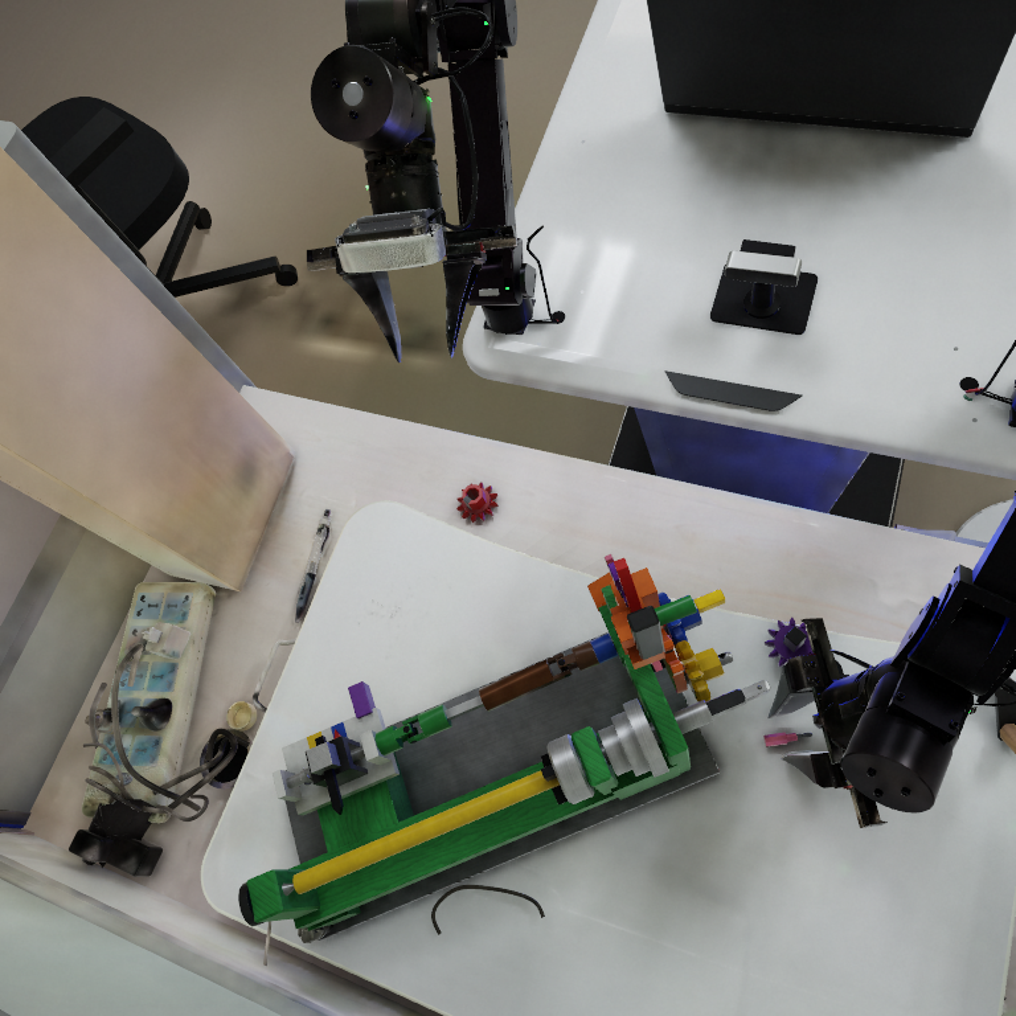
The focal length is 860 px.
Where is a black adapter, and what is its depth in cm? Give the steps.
Position in the image: (85, 844)
Opposite edges: (75, 836), (156, 863)
Apparent size = √((156 − 75)² + (863 − 836)²) = 85 px
True size ≈ 8.8 cm
Distance from the camera = focal length × true size ÷ apparent size = 860 × 8.8 ÷ 85 = 89.0 cm
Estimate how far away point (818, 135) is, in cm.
108.9
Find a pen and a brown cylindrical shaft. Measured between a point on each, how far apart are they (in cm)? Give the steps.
Pen: pixel (319, 548), depth ≈ 102.9 cm
Brown cylindrical shaft: pixel (580, 659), depth ≈ 74.8 cm
Difference in the image plane ≈ 30.2 cm
Depth difference = 102.9 − 74.8 = 28.1 cm
Straight-line distance = √(difference in the image plane² + depth difference²) = √(30.2² + 28.1²) = 41.3 cm
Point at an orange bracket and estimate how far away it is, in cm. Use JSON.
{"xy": [644, 646], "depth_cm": 57.4}
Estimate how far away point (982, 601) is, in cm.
53.8
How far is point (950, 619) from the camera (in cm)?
54.7
